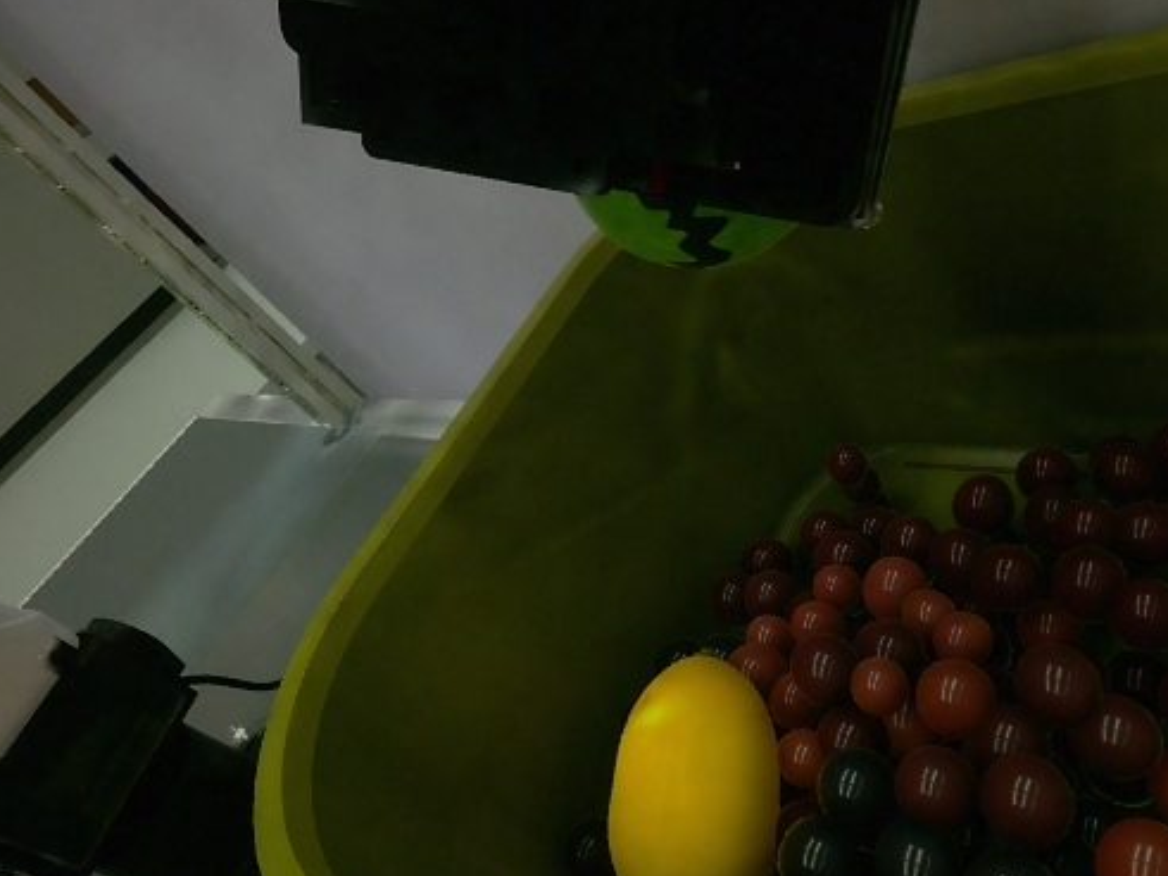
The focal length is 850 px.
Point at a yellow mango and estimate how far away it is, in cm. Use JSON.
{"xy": [700, 848], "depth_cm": 23.1}
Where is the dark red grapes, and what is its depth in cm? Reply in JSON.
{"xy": [1093, 574], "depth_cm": 25.4}
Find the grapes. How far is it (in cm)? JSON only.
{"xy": [1081, 841], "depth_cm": 21.9}
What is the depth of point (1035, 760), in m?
0.208
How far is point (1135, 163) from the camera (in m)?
0.251
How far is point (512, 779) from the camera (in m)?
0.275
